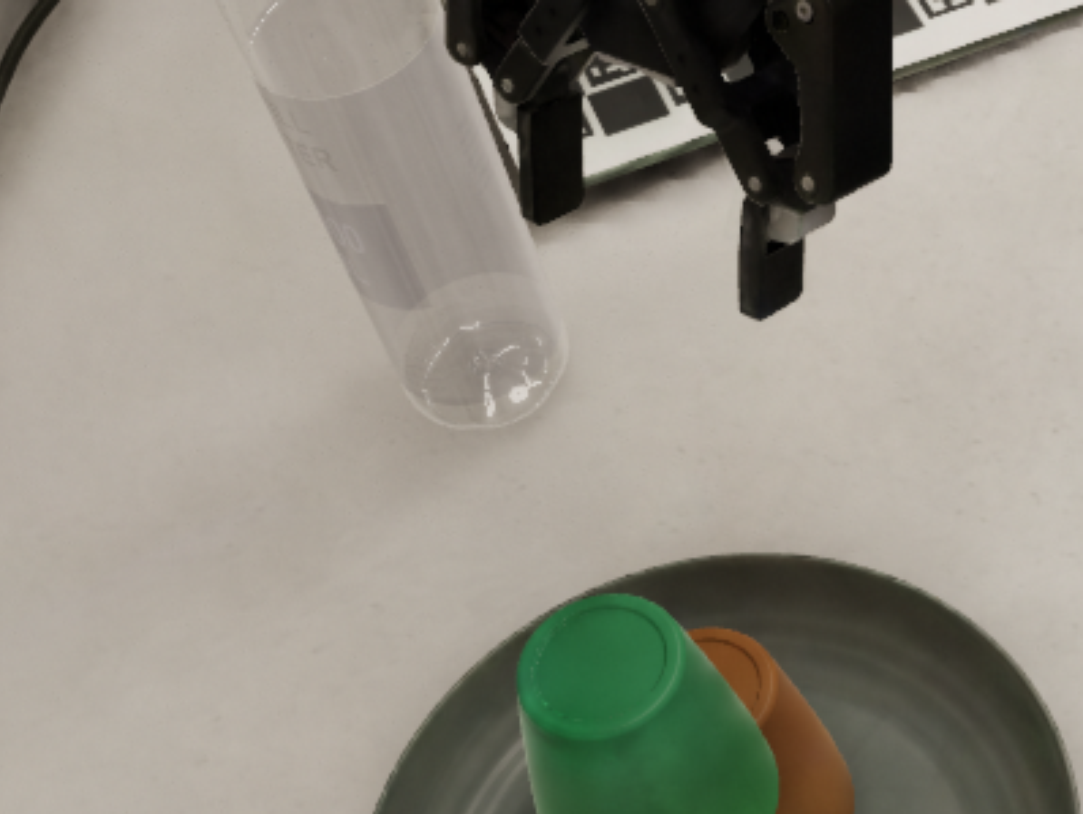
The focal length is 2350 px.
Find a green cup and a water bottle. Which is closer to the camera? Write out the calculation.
Green cup: at (605, 725), depth: about 67.0 cm
Water bottle: at (436, 287), depth: about 89.0 cm
Depths: 67.0 < 89.0
Answer: green cup
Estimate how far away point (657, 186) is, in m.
1.033
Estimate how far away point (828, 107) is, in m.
0.607
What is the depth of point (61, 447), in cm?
100.8
